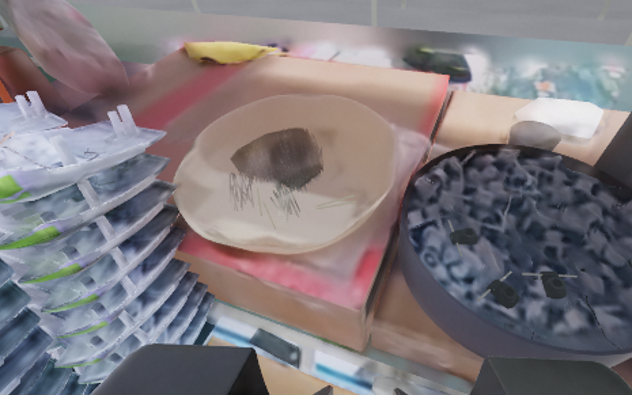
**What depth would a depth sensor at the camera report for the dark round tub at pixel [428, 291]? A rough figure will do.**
22 cm

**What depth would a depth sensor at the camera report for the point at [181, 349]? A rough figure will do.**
5 cm

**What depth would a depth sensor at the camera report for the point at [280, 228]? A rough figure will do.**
28 cm

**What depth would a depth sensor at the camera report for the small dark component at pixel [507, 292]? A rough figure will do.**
20 cm

